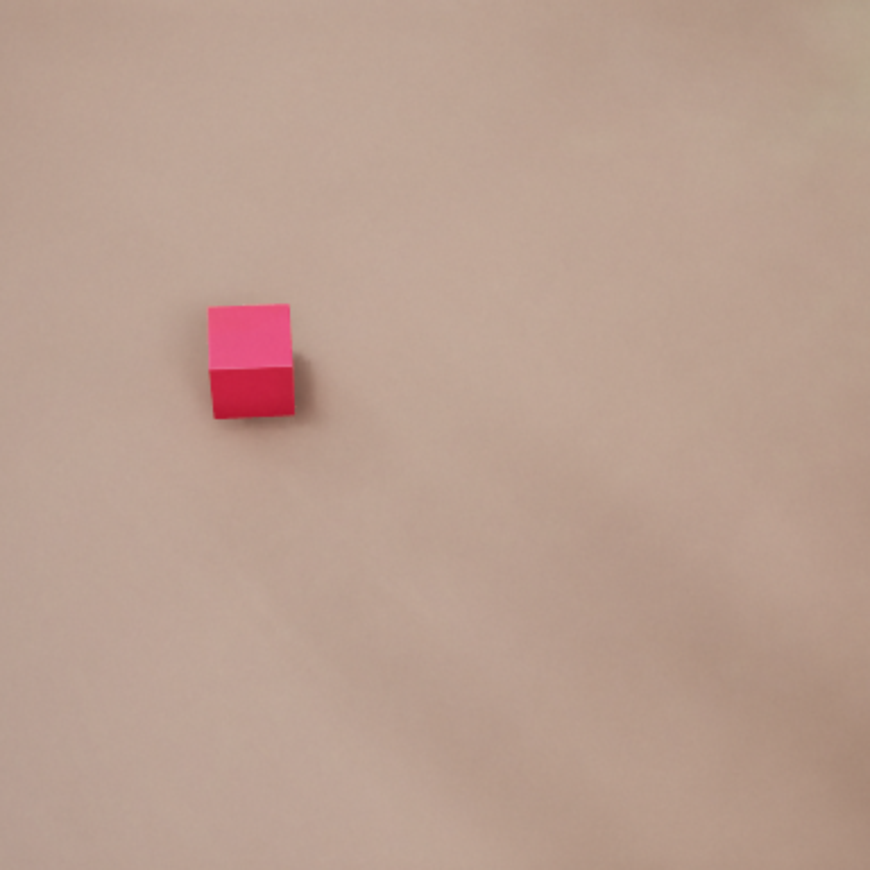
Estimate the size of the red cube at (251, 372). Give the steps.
Physical size ~ 4.8 cm
Edges: (248, 305), (253, 416)
Size in pixels = sqrt((253 - 248)**2 + (416 - 305)**2) = 111 px
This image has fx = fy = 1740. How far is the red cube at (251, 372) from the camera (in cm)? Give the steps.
Depth = focal length * physical size / size in pixels = 1740 * 4.8 / 111 = 75.2 cm
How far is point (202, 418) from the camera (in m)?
0.76
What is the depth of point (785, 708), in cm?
70.6
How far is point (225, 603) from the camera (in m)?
0.71
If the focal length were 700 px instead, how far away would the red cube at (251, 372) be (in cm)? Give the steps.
Depth = focal length * physical size / size in pixels = 700 * 4.8 / 111 = 30.3 cm
